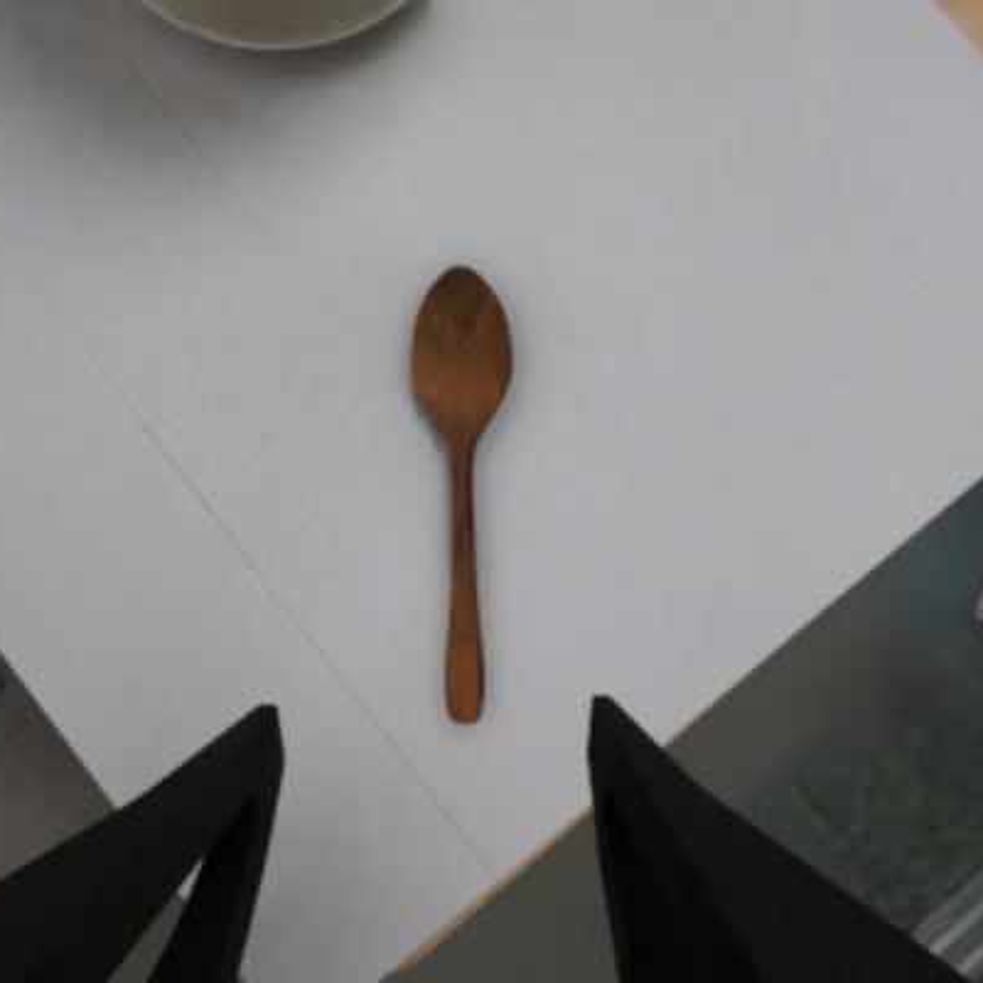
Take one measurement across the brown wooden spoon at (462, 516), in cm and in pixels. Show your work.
Actual size ≈ 19.0 cm
Opposite edges: (462, 265), (462, 724)
Size in pixels = 724 - 265 = 459 px
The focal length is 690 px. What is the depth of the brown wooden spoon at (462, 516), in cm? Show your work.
Depth = focal length * actual size / size in pixels = 690 * 19.0 / 459 = 28.6 cm
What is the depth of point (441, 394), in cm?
29.0
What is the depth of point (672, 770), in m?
0.090
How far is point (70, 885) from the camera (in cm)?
7.0
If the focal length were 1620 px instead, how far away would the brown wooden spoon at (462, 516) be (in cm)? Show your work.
Depth = focal length * actual size / size in pixels = 1620 * 19.0 / 459 = 67.1 cm
